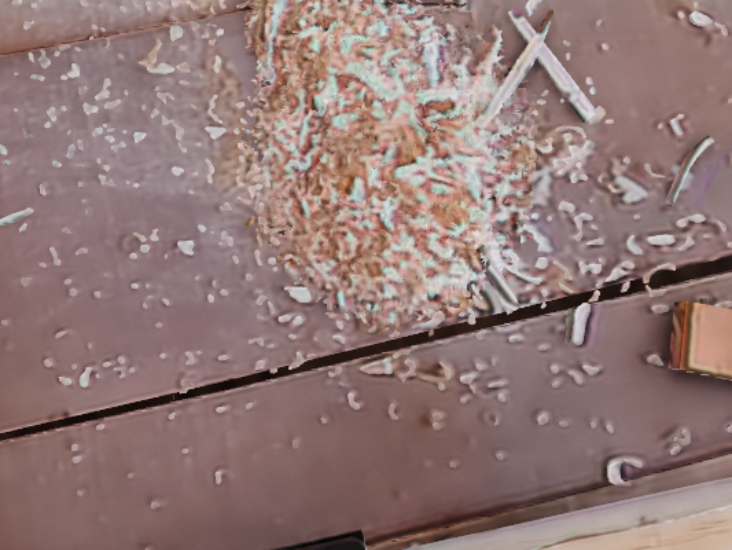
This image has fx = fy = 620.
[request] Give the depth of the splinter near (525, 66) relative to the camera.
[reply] 343 millimeters
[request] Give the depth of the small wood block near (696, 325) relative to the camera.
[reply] 321 millimeters
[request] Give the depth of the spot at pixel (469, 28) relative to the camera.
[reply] 350 millimeters
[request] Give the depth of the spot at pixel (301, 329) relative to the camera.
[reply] 328 millimeters
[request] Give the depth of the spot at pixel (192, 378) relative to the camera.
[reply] 323 millimeters
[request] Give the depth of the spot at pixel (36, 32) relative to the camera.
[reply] 346 millimeters
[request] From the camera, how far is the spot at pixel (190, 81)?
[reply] 340 millimeters
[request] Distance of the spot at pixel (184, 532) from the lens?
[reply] 311 millimeters
